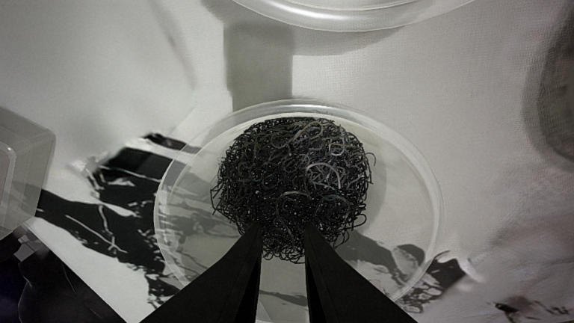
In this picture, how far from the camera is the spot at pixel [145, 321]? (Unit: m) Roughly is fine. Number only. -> 0.05
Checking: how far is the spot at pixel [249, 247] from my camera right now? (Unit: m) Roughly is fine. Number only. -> 0.08
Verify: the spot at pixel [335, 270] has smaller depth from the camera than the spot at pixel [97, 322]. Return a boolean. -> True
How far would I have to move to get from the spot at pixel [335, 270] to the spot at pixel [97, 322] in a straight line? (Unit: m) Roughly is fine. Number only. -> 1.14
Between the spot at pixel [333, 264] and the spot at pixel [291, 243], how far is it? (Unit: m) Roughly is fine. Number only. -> 0.06
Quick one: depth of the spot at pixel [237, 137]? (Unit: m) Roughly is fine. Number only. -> 0.11
